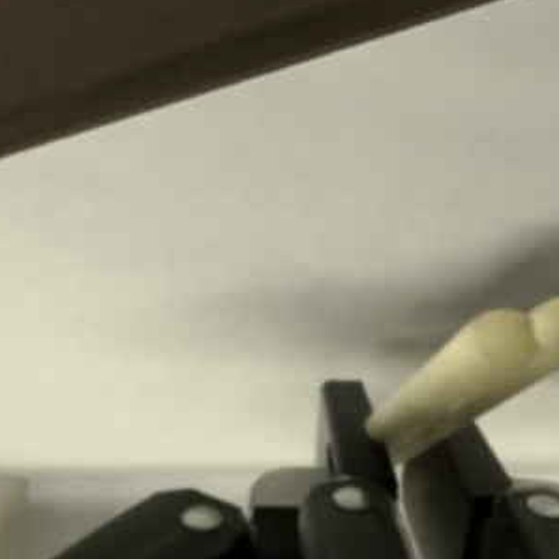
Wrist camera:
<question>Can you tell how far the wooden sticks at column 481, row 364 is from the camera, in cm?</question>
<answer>9.4 centimetres</answer>
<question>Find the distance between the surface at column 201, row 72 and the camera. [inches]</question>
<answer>3.2 inches</answer>
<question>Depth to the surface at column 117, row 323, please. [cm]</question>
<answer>16.7 centimetres</answer>
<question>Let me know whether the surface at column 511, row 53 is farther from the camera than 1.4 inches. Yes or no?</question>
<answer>yes</answer>
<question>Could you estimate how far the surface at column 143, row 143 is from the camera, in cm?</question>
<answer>9.3 centimetres</answer>
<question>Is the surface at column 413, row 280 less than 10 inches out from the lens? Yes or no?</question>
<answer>yes</answer>
